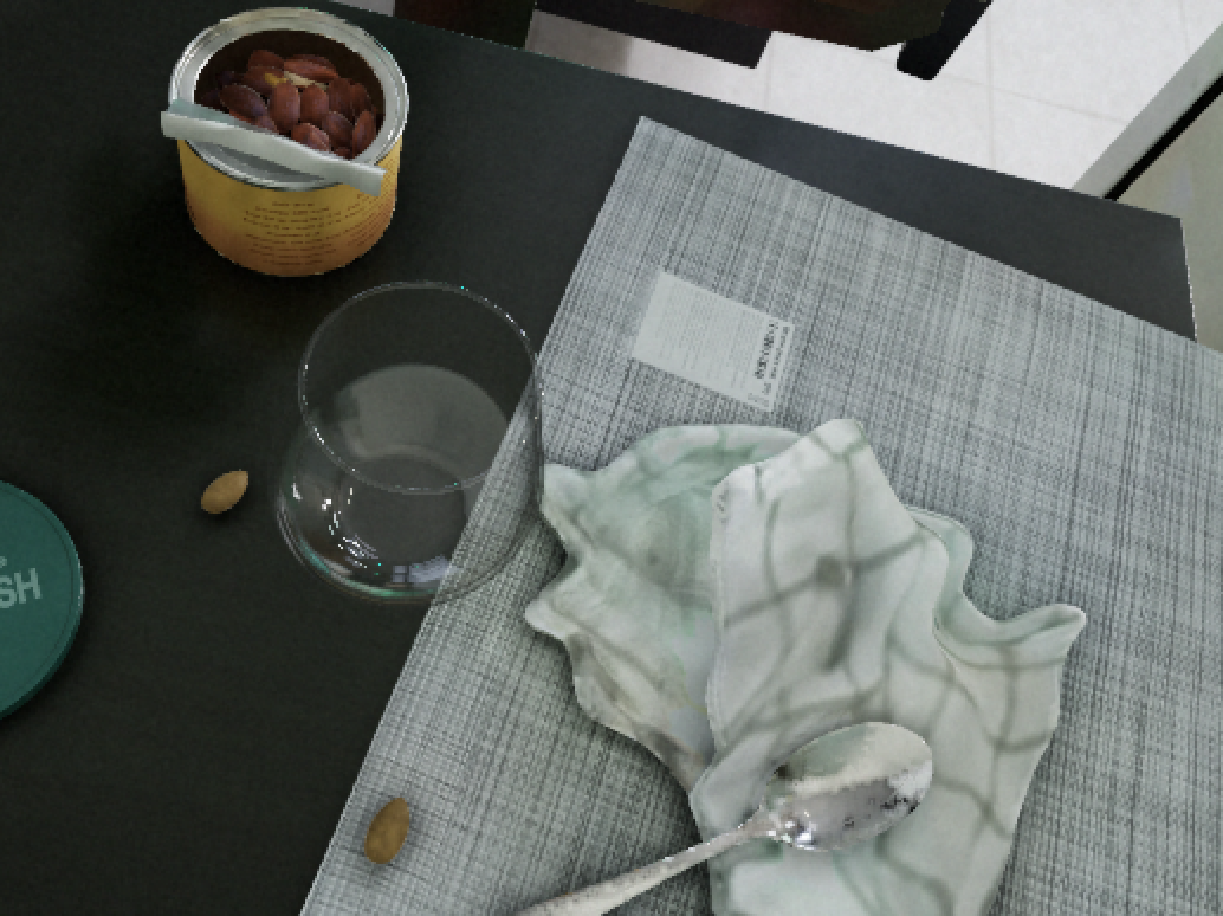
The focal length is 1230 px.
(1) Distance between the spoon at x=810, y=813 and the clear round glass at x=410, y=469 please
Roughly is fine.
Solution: About 7 inches.
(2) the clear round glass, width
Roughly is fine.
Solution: About 3 inches.
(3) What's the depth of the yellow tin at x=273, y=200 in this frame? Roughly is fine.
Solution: About 17 inches.
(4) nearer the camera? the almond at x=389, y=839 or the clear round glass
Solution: The almond.
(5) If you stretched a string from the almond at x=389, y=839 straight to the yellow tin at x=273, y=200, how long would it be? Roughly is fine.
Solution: About 9 inches.
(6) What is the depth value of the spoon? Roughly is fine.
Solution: About 16 inches.
